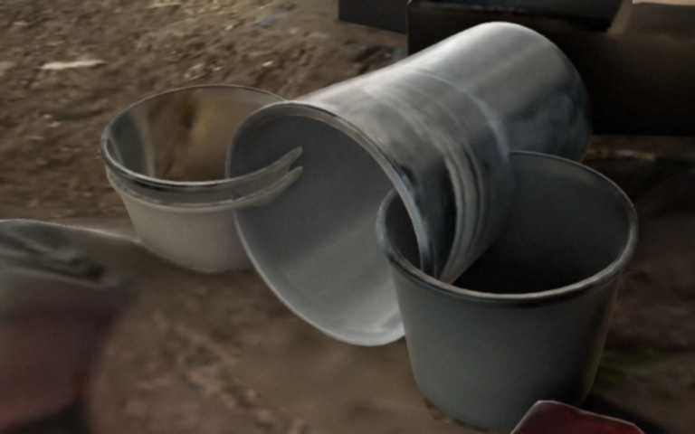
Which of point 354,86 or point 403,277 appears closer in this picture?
point 403,277

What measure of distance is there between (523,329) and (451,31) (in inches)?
10.99

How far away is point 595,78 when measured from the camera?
695mm

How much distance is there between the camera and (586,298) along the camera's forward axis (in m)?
0.49

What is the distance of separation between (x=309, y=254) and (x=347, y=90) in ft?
0.35

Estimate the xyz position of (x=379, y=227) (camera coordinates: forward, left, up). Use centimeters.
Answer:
(52.1, -1.4, -0.5)

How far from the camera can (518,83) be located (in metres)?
0.59

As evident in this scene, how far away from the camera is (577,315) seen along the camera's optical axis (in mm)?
495

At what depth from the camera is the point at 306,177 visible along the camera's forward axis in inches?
24.70

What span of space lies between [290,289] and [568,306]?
0.17 m

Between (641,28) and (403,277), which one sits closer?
(403,277)

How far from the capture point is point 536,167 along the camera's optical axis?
56.7cm

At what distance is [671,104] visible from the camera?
0.69 m

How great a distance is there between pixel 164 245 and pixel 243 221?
5.1 cm

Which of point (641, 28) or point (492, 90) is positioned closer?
point (492, 90)

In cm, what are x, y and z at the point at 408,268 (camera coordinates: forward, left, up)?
(49.5, -2.6, -2.2)

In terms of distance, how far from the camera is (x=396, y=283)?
51.9cm
